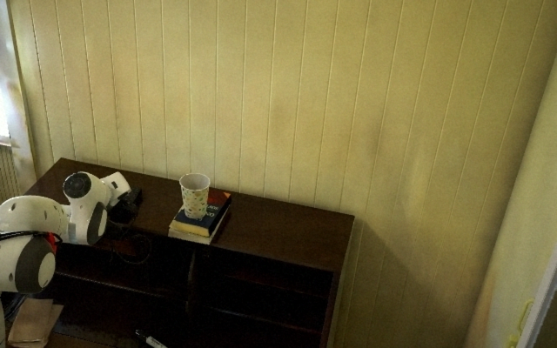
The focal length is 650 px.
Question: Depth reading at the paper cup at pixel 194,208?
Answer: 1.84m

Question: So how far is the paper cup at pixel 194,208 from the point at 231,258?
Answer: 0.25m

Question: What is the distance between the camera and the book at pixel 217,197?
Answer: 1.97m

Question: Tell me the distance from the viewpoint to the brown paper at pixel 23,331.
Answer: 1.86m

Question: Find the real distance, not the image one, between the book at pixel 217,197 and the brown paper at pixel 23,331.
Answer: 0.68m

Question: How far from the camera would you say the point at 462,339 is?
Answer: 2.23m

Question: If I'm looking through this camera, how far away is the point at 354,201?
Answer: 2.03m

